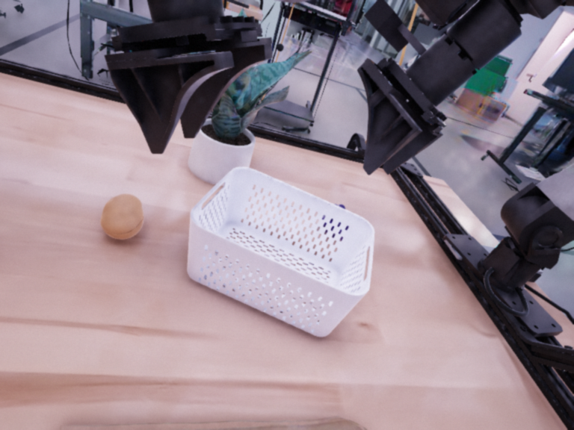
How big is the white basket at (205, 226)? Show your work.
Actual size ≈ 20.0 cm
Opposite edges: (192, 209), (369, 290)
Apparent size = √((369 - 192)² + (290 - 209)²) = 195 px
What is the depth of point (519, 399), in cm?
40.5
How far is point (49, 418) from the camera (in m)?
0.249
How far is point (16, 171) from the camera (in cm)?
43.3
